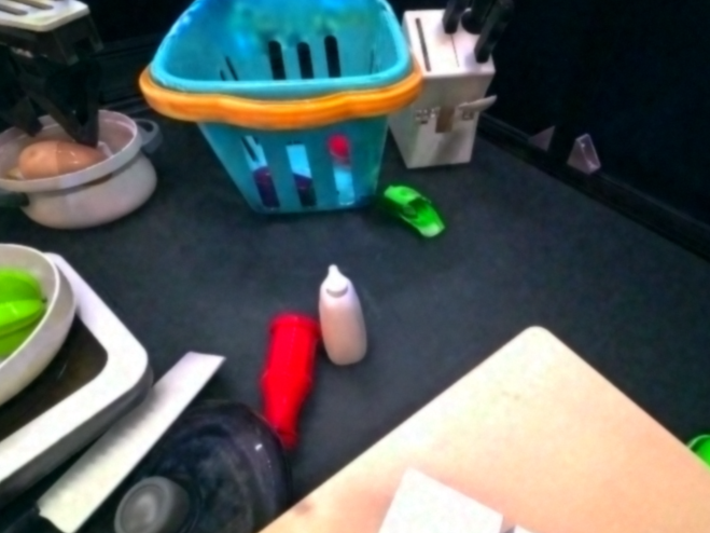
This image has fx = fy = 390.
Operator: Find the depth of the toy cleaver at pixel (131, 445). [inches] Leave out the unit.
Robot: 8.6
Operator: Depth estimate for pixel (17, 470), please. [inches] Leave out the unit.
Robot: 8.0
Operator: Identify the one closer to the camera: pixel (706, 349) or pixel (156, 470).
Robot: pixel (156, 470)
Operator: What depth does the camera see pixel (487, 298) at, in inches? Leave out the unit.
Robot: 11.4
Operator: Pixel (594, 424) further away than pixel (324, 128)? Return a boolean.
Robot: false
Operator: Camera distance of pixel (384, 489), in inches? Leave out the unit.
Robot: 4.3
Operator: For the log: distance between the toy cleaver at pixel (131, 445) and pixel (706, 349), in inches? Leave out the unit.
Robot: 14.6
